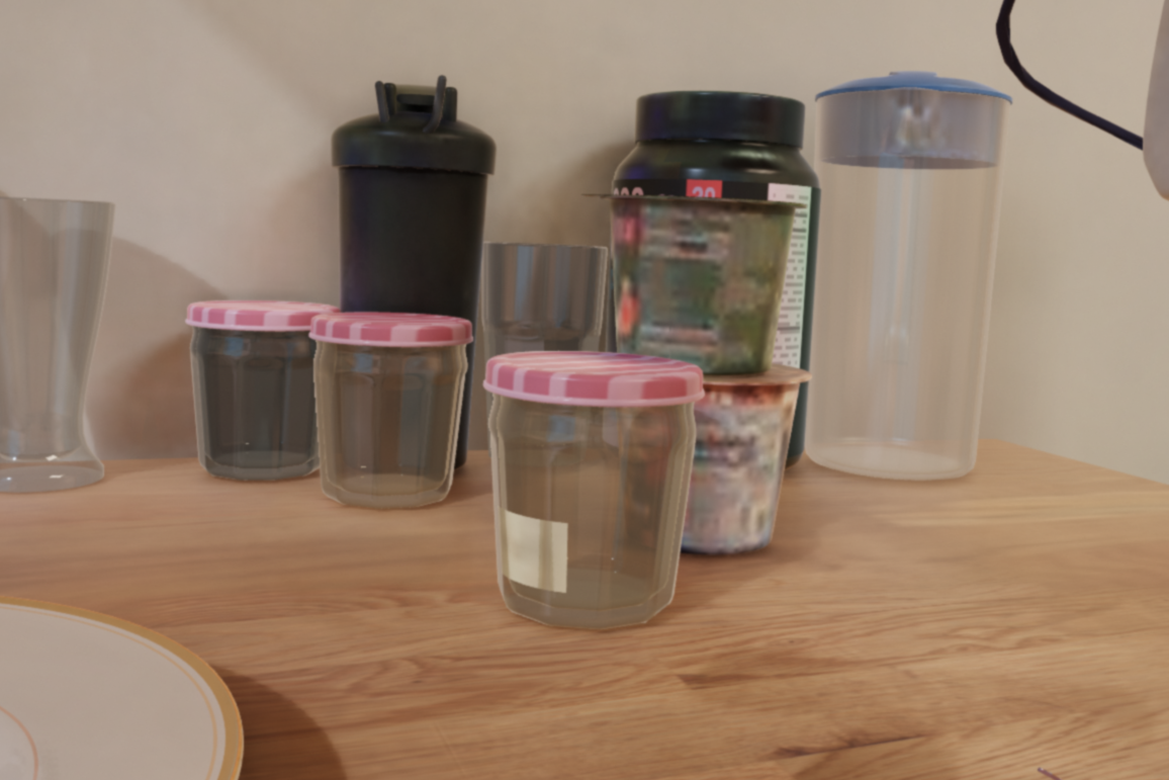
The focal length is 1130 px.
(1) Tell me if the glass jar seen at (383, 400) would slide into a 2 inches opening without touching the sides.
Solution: no
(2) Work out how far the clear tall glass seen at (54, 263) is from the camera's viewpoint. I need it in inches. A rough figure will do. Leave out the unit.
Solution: 22
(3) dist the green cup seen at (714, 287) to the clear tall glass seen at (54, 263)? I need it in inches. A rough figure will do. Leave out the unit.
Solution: 13
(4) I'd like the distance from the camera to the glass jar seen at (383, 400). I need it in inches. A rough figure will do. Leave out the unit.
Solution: 22
